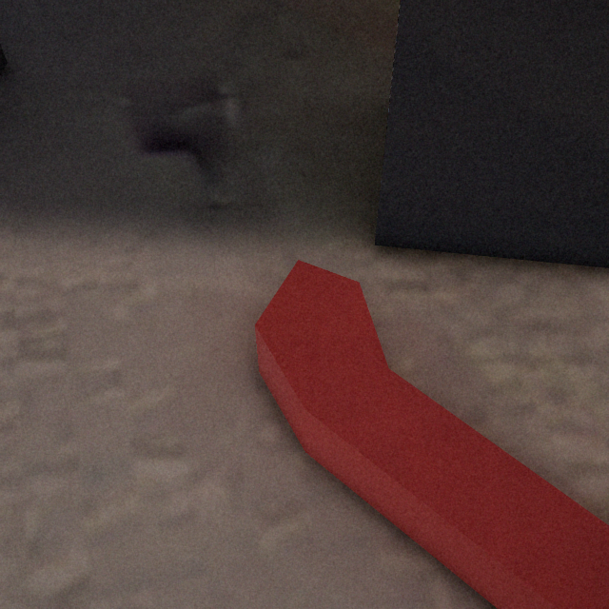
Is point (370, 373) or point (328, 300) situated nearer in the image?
point (370, 373)

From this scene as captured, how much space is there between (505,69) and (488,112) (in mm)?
25

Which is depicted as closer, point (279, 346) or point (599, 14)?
point (599, 14)

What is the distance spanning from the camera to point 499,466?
338 mm

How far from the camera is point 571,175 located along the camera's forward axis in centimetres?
40.4

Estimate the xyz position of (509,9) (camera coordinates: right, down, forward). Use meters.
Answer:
(0.087, -0.126, 0.333)

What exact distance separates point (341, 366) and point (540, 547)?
0.383ft

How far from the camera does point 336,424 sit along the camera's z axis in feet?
1.149

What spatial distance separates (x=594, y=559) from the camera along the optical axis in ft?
1.032

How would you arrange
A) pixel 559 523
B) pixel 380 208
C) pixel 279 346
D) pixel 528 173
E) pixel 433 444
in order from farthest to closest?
pixel 380 208
pixel 528 173
pixel 279 346
pixel 433 444
pixel 559 523

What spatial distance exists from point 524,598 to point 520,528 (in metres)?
0.028

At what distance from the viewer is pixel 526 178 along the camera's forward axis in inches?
16.11

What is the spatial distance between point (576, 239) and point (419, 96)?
5.26 inches

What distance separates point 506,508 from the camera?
0.327 metres

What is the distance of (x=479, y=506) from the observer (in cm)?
32.8

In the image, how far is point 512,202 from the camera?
42.4 centimetres

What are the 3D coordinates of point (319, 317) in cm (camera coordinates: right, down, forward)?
(0.7, 0.6, 38.5)
